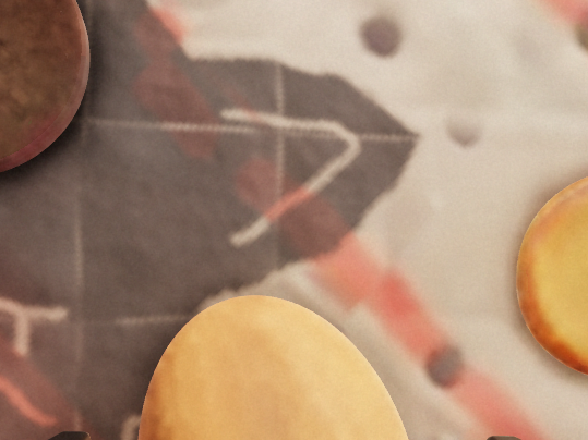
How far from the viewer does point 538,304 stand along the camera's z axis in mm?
140

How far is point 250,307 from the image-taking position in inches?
4.26

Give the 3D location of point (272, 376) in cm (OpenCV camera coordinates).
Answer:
(-0.3, 2.2, 9.8)

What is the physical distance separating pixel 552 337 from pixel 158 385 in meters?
0.080

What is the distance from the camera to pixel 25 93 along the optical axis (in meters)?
0.124

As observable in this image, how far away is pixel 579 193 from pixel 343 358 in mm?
68

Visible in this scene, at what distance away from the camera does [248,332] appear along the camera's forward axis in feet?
0.337

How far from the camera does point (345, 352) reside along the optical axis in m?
0.107

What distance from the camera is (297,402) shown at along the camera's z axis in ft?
0.316

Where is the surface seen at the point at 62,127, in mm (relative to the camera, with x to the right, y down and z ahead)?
(-42, -17, 129)

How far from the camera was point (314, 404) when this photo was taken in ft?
0.318

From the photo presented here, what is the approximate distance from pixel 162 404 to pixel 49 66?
0.209 feet

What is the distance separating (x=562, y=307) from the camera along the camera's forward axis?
139 mm

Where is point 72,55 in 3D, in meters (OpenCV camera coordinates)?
(-0.040, -0.029, 0.126)

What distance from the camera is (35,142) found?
0.124 meters
